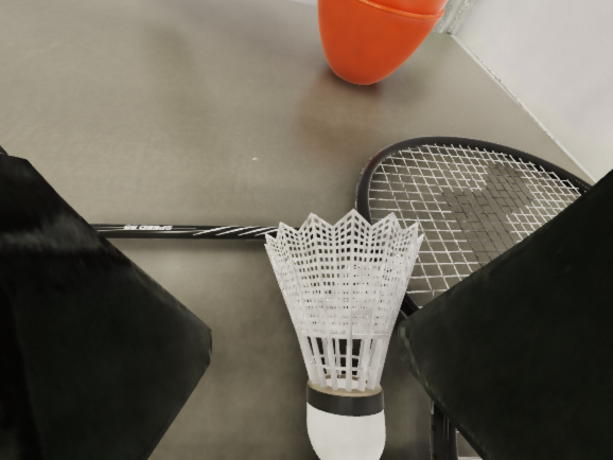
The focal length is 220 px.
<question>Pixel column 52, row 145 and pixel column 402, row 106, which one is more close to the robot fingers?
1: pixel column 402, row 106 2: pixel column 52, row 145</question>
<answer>2</answer>
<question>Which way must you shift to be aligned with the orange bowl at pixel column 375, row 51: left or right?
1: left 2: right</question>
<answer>2</answer>
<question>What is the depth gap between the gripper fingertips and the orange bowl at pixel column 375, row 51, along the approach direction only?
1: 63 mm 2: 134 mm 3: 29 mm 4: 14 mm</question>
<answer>2</answer>
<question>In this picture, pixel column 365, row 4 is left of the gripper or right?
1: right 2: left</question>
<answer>1</answer>
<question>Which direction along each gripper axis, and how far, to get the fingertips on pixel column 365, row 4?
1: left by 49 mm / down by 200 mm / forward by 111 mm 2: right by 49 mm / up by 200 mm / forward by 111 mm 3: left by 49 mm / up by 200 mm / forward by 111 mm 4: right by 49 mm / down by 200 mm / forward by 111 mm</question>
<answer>2</answer>
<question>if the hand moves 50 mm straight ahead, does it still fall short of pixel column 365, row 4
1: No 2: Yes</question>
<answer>2</answer>
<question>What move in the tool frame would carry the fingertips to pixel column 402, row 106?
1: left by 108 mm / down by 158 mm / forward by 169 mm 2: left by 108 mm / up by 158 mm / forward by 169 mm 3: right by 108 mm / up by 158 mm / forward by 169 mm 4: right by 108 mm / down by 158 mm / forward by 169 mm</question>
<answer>3</answer>
